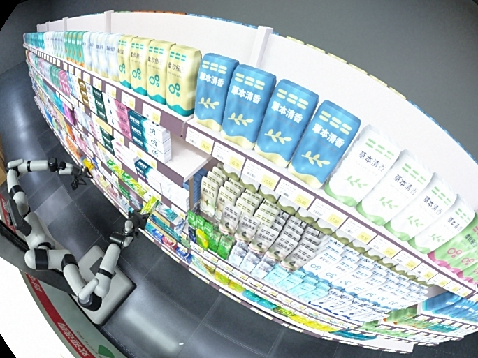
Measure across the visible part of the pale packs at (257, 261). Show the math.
Actual size ≈ 19.9 cm
Edge pixels: (232, 247), (271, 270)
Apparent size = √((271 - 232)² + (270 - 247)²) = 45 px
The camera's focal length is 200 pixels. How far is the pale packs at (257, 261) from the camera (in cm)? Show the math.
Distance = focal length · actual size / apparent size = 200 · 19.9 / 45 = 88.4 cm
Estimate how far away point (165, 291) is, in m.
1.356
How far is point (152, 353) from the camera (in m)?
0.997
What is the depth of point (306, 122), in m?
0.388
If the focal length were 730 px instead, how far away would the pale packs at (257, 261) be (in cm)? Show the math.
Distance = focal length · actual size / apparent size = 730 · 19.9 / 45 = 322.8 cm
